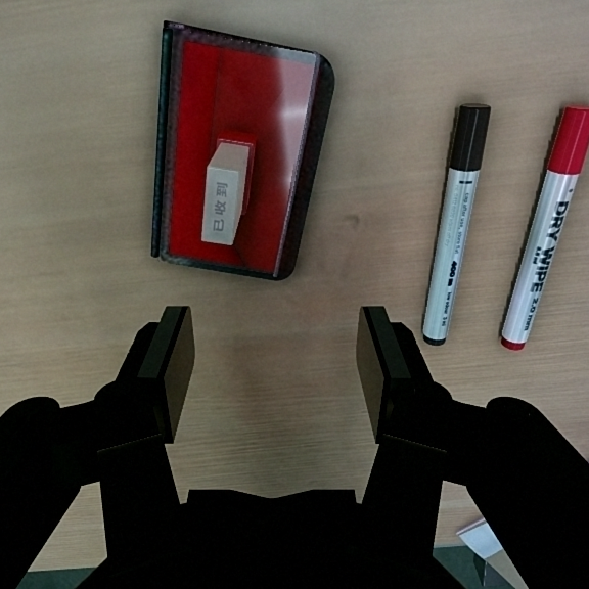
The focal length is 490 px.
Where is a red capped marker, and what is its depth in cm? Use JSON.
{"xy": [542, 227], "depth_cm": 28.0}
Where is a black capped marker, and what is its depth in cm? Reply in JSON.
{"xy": [453, 219], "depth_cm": 27.6}
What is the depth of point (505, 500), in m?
0.11
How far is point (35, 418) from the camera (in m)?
0.11
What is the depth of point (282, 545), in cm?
8.2
